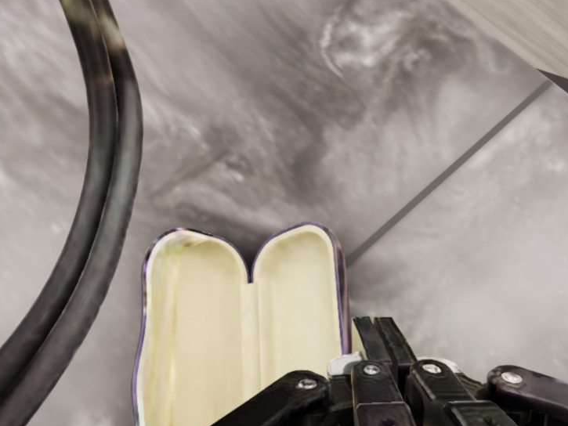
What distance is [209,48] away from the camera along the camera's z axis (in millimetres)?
323

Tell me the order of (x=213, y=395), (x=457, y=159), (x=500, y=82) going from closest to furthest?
1. (x=213, y=395)
2. (x=457, y=159)
3. (x=500, y=82)

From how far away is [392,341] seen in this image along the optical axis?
0.457 feet

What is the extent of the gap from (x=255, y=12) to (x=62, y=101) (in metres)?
0.15

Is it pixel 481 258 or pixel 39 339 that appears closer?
pixel 39 339

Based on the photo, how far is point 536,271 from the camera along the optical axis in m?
0.26

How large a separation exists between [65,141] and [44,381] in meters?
0.27

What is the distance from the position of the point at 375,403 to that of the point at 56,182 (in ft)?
0.85

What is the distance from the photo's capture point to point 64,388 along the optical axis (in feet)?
0.78

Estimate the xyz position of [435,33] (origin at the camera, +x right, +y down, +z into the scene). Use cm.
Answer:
(10.9, -12.9, 32.5)

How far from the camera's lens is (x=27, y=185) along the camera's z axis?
28.5 centimetres

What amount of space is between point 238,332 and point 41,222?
142 mm

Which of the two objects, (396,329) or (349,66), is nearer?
(396,329)

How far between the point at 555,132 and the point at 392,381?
25.6 cm

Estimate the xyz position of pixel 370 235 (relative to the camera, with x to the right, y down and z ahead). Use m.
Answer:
(0.053, 0.014, 0.267)

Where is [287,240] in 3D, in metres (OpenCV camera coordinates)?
(0.002, 0.016, 0.242)

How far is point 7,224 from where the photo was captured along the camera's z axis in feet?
0.90

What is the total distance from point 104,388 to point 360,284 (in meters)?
0.15

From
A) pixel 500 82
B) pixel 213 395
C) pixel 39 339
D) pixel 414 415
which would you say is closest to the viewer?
pixel 39 339

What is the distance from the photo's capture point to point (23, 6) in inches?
13.41

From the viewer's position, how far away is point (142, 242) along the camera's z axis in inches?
10.56

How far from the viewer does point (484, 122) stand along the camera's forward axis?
29.6cm
